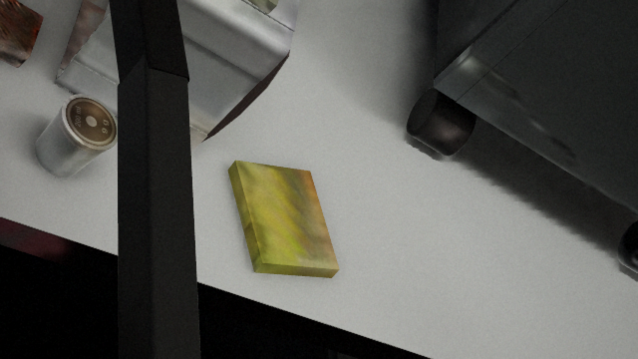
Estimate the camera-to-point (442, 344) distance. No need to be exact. It's 108 centimeters away.
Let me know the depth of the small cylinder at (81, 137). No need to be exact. I'd estimate 90 centimeters.
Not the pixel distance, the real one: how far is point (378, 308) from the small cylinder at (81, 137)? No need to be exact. roughly 29 centimeters
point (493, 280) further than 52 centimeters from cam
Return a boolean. True
